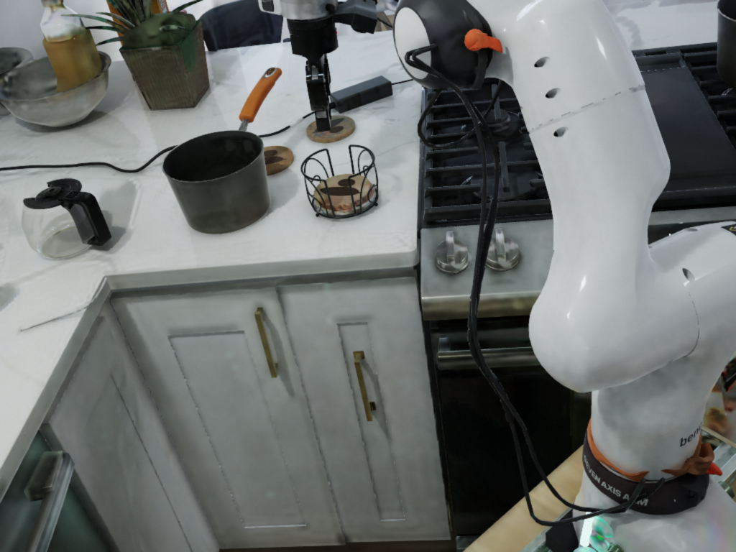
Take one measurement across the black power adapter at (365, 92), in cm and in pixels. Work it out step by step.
True size ≈ 12.8 cm
Endpoints: (335, 103), (391, 83)
Apparent size = √((391 − 335)² + (103 − 83)²) = 59 px
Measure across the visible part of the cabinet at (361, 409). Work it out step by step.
True size ≈ 23.3 cm
Endpoints: (311, 416), (433, 400)
Apparent size = √((433 − 311)² + (416 − 400)²) = 123 px
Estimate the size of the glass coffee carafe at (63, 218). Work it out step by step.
True size ≈ 13.5 cm
Endpoints: (24, 234), (98, 204)
Apparent size = √((98 − 24)² + (234 − 204)²) = 80 px
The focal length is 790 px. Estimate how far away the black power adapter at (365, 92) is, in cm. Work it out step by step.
Distance = focal length × true size / apparent size = 790 × 12.8 / 59 = 171.4 cm
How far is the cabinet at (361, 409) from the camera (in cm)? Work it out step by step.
Distance = focal length × true size / apparent size = 790 × 23.3 / 123 = 149.7 cm
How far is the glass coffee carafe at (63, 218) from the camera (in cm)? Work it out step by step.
Distance = focal length × true size / apparent size = 790 × 13.5 / 80 = 133.3 cm
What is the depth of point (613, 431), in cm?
79.5
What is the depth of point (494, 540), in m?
1.021
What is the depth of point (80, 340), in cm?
117.7
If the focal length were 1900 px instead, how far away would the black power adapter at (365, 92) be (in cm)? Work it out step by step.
Distance = focal length × true size / apparent size = 1900 × 12.8 / 59 = 412.2 cm
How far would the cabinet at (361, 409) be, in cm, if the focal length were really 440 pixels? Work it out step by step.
Distance = focal length × true size / apparent size = 440 × 23.3 / 123 = 83.3 cm
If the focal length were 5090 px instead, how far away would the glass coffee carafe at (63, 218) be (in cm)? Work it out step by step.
Distance = focal length × true size / apparent size = 5090 × 13.5 / 80 = 858.9 cm
